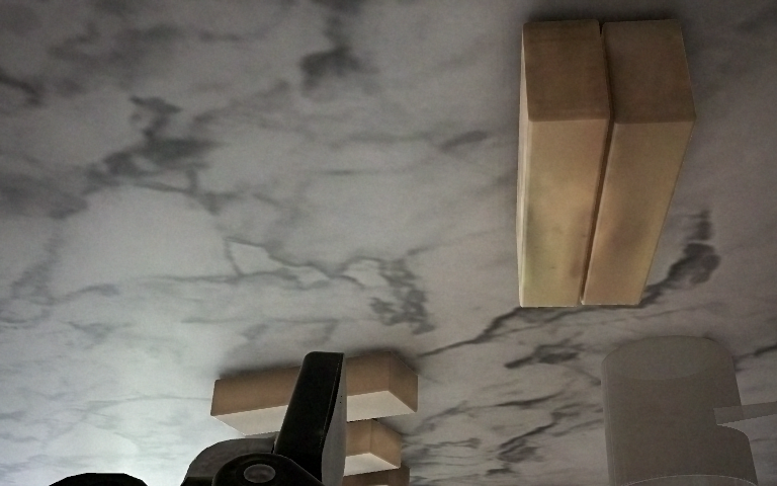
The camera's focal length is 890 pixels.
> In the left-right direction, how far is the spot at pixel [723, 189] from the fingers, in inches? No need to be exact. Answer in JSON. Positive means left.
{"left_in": -2}
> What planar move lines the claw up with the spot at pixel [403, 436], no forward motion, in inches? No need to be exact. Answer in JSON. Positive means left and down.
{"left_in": 1, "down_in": 5}
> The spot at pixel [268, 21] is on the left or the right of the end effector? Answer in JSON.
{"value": "left"}
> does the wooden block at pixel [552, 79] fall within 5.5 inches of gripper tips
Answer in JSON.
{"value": true}
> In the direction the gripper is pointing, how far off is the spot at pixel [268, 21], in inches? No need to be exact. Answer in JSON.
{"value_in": 1}
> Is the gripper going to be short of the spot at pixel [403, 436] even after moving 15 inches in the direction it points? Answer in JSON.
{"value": false}
